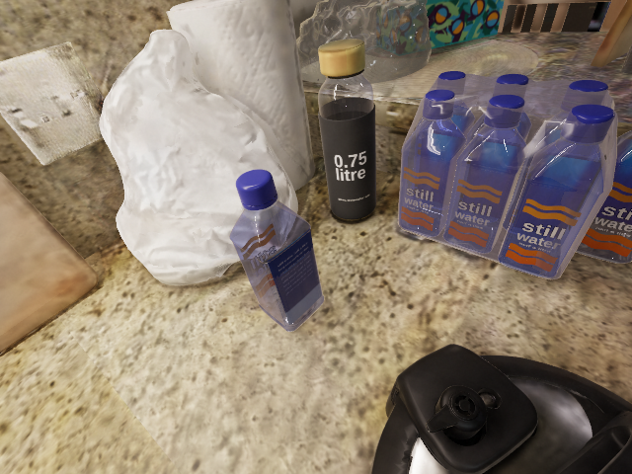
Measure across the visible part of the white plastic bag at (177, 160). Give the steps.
Physical span ~ 20.6 cm
Opposite edges: (118, 210), (240, 108)
Span in pixels = sqrt((240 - 118)**2 + (210 - 108)**2) = 159 px
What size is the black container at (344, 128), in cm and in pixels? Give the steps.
Physical span ~ 19.1 cm
Opposite edges: (342, 79), (360, 218)
Span in pixels = sqrt((360 - 342)**2 + (218 - 79)**2) = 140 px
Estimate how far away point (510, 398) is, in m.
0.222
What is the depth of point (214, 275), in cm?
41.2
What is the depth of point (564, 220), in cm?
30.3
